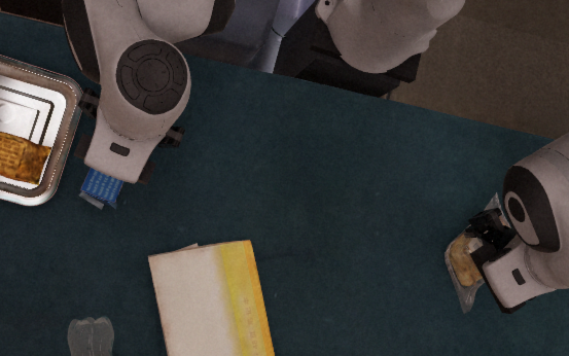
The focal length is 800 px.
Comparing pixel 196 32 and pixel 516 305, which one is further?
pixel 516 305

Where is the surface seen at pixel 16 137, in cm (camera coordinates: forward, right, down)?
(104.8, -34.9, -5.3)

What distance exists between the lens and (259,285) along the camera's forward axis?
1155 millimetres

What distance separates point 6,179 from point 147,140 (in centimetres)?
29.6

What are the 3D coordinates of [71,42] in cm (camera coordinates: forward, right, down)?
(82.4, -21.9, -13.9)

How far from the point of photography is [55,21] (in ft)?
4.517

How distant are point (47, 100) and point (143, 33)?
1.281ft

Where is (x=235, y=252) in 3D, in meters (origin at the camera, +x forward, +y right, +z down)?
(1.148, -0.071, 0.107)

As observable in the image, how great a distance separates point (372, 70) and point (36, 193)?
0.521 m

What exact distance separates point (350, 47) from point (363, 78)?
86 mm

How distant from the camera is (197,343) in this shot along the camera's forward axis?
3.651 feet

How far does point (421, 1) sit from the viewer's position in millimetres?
938

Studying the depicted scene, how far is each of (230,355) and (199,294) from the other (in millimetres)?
97

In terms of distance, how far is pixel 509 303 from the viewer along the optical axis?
1.018 m

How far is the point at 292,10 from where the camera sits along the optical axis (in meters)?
1.596

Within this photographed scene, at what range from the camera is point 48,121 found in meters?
1.108

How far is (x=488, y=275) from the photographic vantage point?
40.20 inches

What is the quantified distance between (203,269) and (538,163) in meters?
0.478

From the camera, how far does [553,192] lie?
2.987ft
